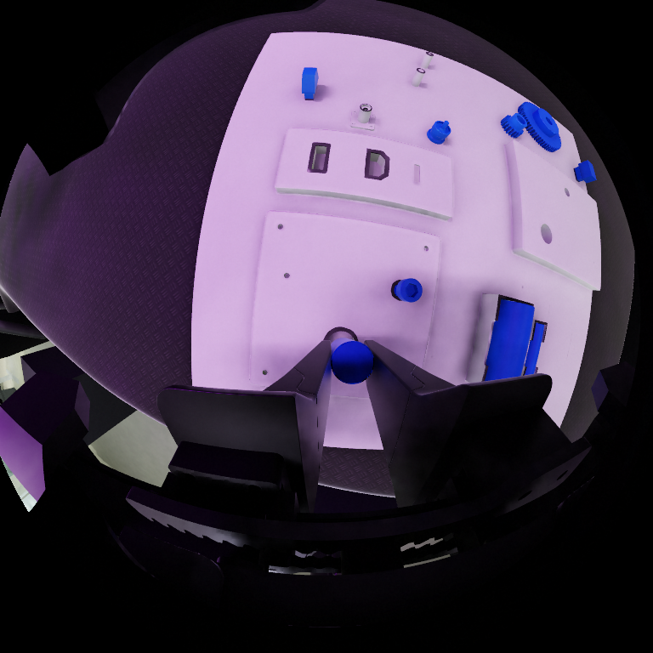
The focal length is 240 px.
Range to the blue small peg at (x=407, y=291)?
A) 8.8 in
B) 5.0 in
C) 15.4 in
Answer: B
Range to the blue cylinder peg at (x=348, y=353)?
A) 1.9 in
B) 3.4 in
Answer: B
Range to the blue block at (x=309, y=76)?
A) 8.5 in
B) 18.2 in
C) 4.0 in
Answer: C
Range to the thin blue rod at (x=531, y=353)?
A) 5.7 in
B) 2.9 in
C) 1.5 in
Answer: A
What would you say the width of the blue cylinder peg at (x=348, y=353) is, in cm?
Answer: 1.6 cm
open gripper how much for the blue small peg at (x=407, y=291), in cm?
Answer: 1.4 cm
